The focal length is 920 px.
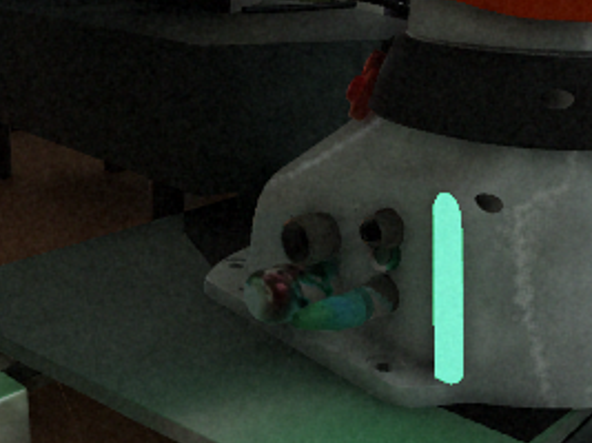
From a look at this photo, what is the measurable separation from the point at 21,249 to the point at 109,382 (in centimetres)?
29.7

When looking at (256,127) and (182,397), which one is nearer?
(182,397)

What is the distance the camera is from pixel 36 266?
50.0 centimetres

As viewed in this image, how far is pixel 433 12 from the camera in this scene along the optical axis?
0.373 m

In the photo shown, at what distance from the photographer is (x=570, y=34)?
0.347m

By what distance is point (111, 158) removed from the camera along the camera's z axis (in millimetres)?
615

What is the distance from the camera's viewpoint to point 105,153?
2.033ft

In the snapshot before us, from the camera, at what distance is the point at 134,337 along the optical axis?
1.377 feet

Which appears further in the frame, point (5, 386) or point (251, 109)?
point (251, 109)

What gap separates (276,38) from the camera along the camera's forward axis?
0.569 metres

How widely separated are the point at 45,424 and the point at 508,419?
0.210m

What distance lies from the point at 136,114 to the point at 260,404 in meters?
0.275

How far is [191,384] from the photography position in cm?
37.9

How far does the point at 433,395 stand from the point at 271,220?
0.128m

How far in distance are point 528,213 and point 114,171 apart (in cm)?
55.3

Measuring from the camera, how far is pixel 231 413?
0.358 meters

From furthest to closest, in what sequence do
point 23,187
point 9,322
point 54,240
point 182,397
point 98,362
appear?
point 23,187 → point 54,240 → point 9,322 → point 98,362 → point 182,397

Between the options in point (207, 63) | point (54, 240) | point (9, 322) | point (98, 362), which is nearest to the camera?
point (98, 362)

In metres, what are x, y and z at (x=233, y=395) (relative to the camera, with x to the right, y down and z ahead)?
(-0.025, 0.071, 0.372)

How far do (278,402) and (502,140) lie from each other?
134 millimetres

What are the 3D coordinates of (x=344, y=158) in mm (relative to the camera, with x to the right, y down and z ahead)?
(22, -28, 415)

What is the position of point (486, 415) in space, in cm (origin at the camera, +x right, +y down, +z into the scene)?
(7.5, 7.6, 36.8)

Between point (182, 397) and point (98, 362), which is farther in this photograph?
point (98, 362)
